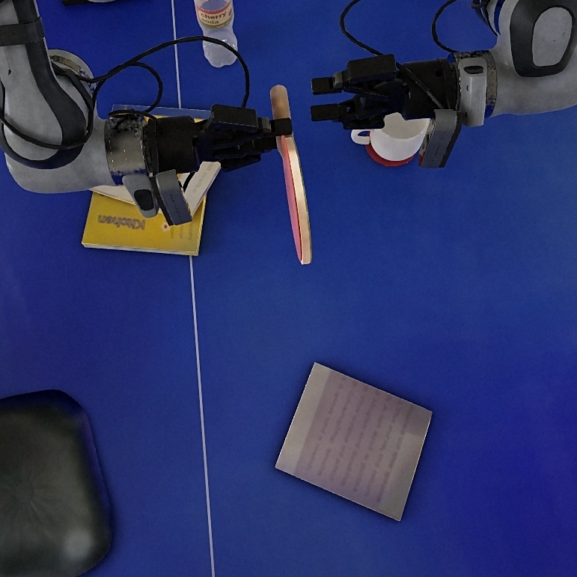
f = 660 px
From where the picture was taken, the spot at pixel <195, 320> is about 1.06 meters away.
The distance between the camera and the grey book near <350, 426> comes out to 1.00 meters.
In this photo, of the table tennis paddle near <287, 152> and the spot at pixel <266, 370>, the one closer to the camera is the table tennis paddle near <287, 152>.
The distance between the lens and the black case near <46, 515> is 0.95 meters.
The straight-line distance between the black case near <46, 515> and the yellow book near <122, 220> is 0.47 meters.
